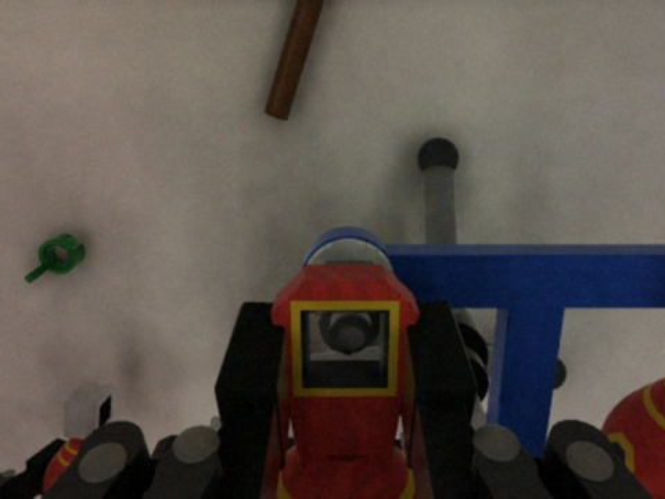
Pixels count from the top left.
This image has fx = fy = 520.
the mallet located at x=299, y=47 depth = 219 millimetres.
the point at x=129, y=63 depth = 236 millimetres.
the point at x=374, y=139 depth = 243 millimetres.
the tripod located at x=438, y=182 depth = 225 millimetres.
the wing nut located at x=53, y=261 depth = 261 millimetres.
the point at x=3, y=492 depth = 226 millimetres.
